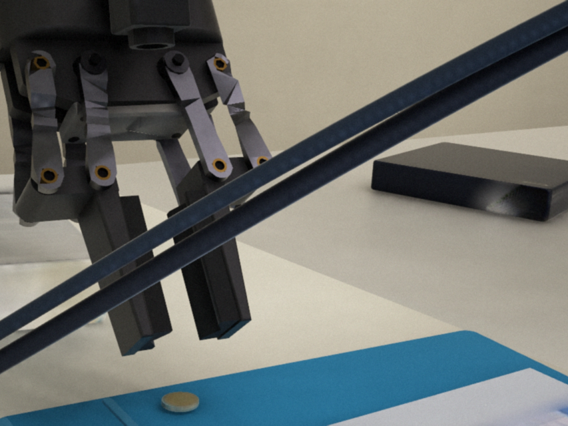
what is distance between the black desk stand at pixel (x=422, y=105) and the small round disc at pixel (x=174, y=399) 19.2 centimetres
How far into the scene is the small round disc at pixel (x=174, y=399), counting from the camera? 37.4 centimetres
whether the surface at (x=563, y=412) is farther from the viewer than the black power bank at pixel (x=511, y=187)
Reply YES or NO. NO
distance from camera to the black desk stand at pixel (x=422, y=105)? 22.5 centimetres
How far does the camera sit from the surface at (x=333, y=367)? 42.1 centimetres
